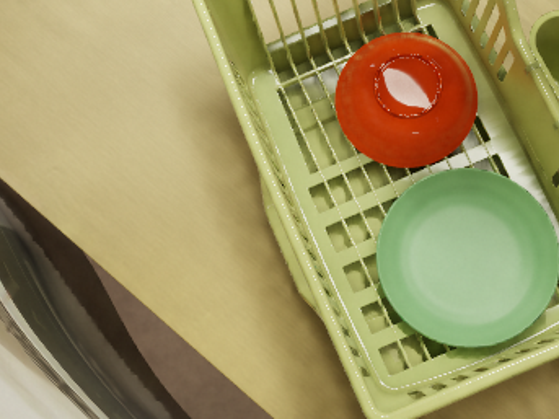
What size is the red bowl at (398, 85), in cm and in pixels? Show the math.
Real size ≈ 14.7 cm
Edge pixels: (335, 100), (477, 100)
Size in pixels = 477 - 335 = 142 px
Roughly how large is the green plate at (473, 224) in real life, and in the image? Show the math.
Real size ≈ 17.9 cm
Edge pixels: (402, 192), (532, 322)
Size in pixels = √((532 - 402)² + (322 - 192)²) = 184 px
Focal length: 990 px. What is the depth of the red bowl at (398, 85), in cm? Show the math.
Depth = focal length × real size / size in pixels = 990 × 14.7 / 142 = 102.5 cm
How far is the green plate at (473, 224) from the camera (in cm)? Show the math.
Depth = focal length × real size / size in pixels = 990 × 17.9 / 184 = 96.3 cm
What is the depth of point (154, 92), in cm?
113.2
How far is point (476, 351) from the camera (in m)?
0.981
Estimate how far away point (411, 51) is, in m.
1.013
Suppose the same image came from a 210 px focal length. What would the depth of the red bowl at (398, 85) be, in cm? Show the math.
Depth = focal length × real size / size in pixels = 210 × 14.7 / 142 = 21.7 cm
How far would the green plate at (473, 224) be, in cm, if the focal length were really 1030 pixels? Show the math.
Depth = focal length × real size / size in pixels = 1030 × 17.9 / 184 = 100.2 cm
